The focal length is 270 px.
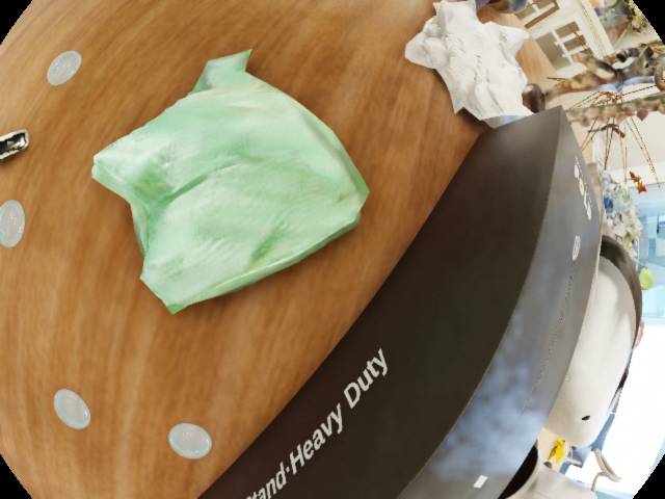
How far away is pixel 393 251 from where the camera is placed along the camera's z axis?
122 mm

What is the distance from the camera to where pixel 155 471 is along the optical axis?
0.234 feet

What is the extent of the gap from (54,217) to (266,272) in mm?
90

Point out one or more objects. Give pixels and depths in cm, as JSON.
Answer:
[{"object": "white crumpled tissue", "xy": [500, 86], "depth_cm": 13.5}, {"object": "glass pebble", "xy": [186, 438], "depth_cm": 7.4}, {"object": "green crumpled wrapper", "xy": [251, 189], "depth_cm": 7.5}, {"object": "brown ornament", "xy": [540, 101], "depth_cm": 15.4}, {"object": "long black box", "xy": [462, 401], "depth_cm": 5.1}]

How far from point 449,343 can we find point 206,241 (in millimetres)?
72

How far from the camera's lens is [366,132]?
118mm

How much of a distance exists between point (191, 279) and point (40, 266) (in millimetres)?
75

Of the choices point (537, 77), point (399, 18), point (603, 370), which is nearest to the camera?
point (603, 370)

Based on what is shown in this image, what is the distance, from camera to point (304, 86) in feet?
0.348

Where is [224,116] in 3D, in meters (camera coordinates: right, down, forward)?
(-0.033, -0.041, 0.072)

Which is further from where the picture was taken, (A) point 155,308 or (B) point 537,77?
(B) point 537,77

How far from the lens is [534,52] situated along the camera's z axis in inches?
10.63

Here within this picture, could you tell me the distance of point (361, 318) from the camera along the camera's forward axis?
4.32 inches

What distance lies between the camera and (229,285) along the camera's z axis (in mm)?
78

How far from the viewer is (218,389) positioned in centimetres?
8.8

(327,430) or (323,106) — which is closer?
(327,430)

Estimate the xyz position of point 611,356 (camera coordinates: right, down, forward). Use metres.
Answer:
(0.156, 0.059, 0.083)

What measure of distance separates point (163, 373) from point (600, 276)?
9.24 inches
